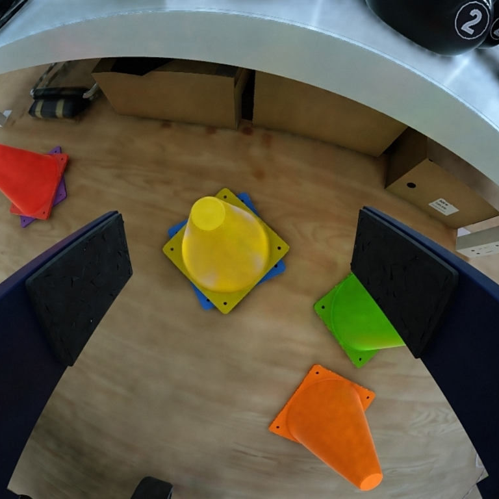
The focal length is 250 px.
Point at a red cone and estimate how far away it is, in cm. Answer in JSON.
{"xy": [36, 190], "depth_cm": 31.8}
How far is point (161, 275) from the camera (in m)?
0.349
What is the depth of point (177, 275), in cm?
35.0
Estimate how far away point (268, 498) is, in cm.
29.4
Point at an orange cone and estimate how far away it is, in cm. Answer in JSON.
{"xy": [325, 407], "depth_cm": 27.1}
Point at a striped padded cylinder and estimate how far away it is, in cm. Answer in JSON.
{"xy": [58, 102], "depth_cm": 36.5}
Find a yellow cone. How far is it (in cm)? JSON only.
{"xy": [227, 244], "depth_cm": 20.3}
